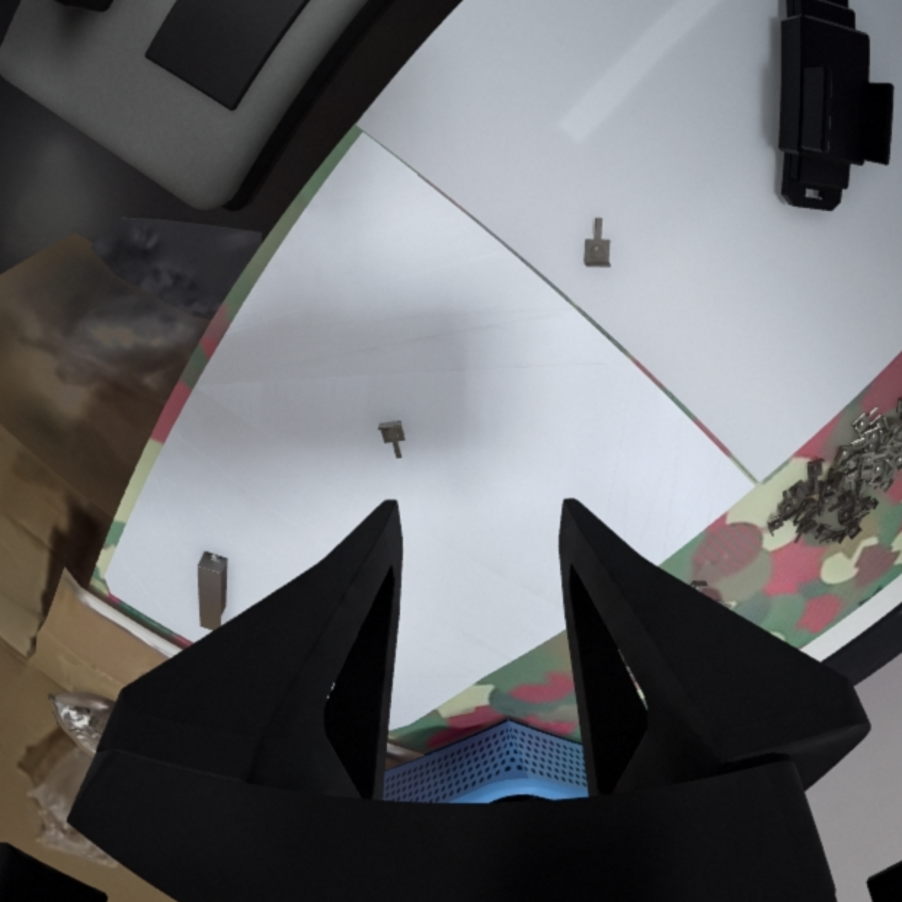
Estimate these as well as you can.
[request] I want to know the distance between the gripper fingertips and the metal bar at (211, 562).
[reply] Around 0.167 m to the metal bar at (211, 562).
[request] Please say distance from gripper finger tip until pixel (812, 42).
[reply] roughly 0.164 m
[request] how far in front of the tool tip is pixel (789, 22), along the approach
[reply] 0.065 m from the fingertips.
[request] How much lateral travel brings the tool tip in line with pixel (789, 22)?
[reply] Should be 0.094 m right.
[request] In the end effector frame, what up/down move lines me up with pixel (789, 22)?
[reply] 0.124 m up.
